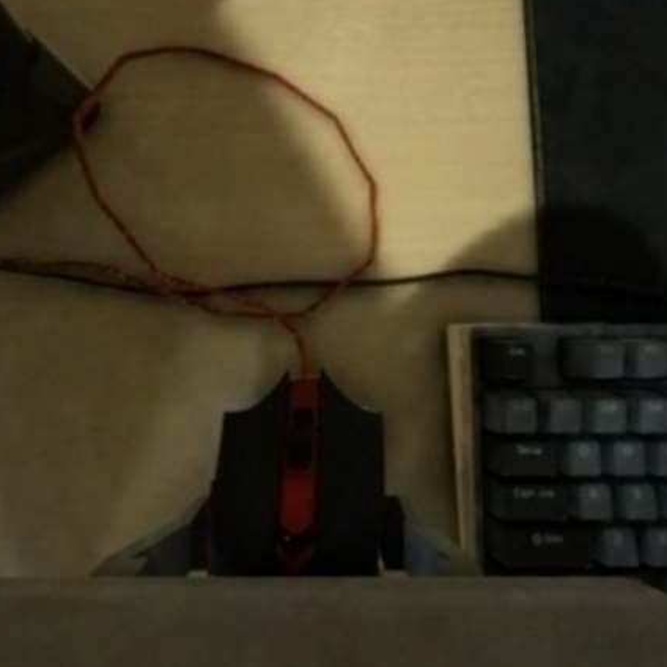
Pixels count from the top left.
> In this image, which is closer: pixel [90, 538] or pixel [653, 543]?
pixel [653, 543]
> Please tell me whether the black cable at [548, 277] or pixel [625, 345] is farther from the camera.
the black cable at [548, 277]
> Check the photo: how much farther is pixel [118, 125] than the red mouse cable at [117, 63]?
2.2 cm
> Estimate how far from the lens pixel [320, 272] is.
14.3 cm
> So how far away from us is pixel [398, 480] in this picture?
14.5 cm
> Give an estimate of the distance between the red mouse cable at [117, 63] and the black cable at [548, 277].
28.2 cm
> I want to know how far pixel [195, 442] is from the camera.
14.7 cm
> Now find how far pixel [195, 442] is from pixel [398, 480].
11.9 cm
